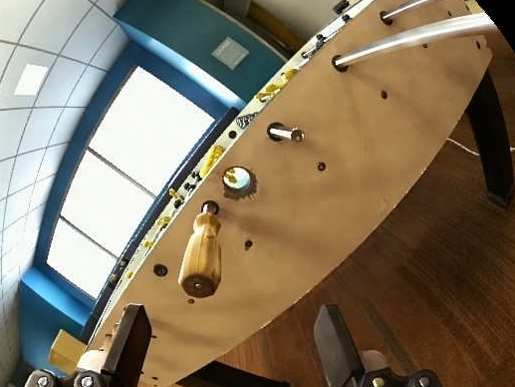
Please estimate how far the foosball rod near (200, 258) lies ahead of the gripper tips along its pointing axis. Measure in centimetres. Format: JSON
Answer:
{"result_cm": 8.2}
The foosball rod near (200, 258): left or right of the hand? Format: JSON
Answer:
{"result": "left"}
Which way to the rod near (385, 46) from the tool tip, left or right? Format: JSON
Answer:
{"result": "right"}
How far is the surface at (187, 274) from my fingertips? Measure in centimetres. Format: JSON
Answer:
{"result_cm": 8.4}
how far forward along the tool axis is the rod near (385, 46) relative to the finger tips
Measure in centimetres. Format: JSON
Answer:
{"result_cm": 12.6}
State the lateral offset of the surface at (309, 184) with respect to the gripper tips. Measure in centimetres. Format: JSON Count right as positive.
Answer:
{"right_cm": 11.6}
